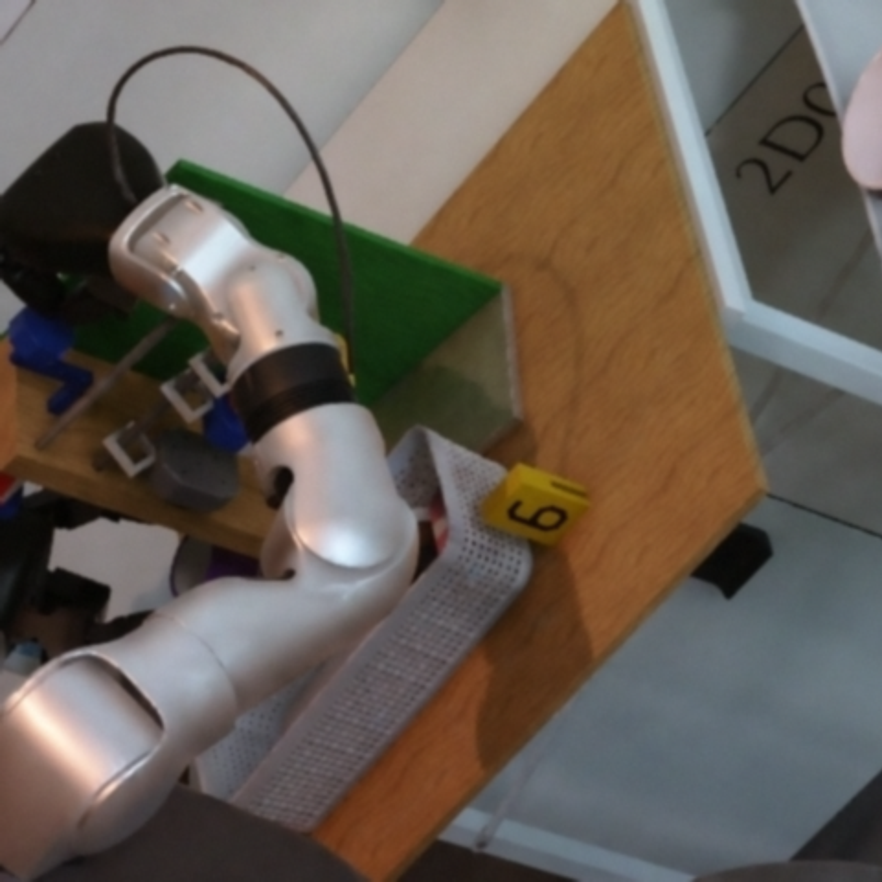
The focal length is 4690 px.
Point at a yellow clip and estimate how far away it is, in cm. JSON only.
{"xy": [531, 497], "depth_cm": 250.5}
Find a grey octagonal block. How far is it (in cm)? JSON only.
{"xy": [186, 474], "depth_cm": 260.9}
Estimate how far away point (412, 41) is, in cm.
284.8
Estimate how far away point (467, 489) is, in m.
2.549
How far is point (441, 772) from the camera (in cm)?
256.0
